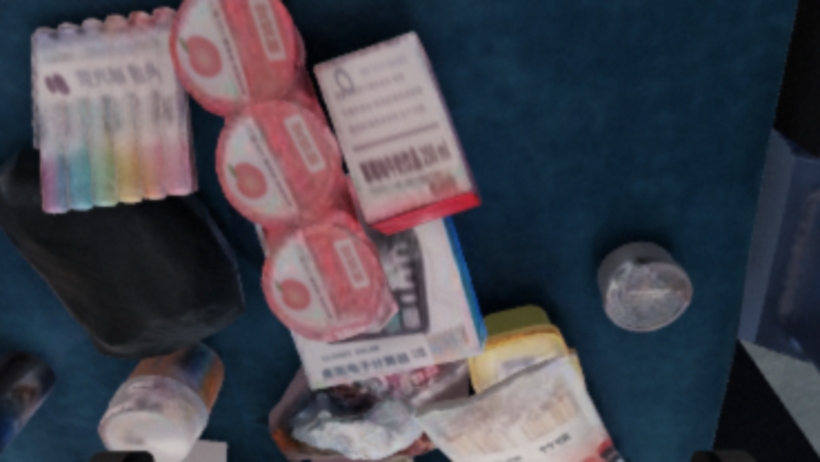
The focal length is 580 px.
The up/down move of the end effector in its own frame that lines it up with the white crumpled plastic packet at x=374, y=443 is 27.9 cm down.
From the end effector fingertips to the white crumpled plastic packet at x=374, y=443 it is 37.6 cm.
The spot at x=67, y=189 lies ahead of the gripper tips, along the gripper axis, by 24.9 cm.
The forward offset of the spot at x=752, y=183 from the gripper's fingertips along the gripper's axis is 30.6 cm.
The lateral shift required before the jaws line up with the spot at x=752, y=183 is 22.9 cm right.
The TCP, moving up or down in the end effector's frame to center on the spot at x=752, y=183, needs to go 8.3 cm down.
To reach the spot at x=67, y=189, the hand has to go left.
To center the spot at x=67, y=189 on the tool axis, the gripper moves 21.6 cm left and 6.3 cm down.
